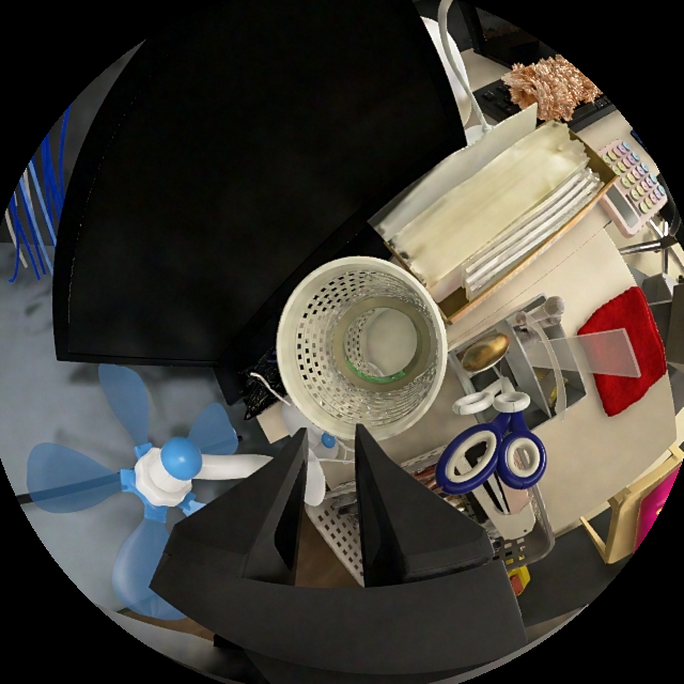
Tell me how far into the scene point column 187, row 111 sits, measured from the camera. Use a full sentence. The depth of point column 187, row 111 is 8 cm.
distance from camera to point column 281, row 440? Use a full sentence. The estimated depth of point column 281, row 440 from the camera is 46 cm.
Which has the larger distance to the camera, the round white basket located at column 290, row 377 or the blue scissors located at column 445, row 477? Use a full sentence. When the round white basket located at column 290, row 377 and the blue scissors located at column 445, row 477 are compared by camera distance, the farther is the round white basket.
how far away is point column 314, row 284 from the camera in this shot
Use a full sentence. The range from the camera to point column 314, row 284 is 20 cm.
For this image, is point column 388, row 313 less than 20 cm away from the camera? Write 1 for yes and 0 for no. 0
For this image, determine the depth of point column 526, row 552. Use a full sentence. The picture puts point column 526, row 552 at a depth of 17 cm.
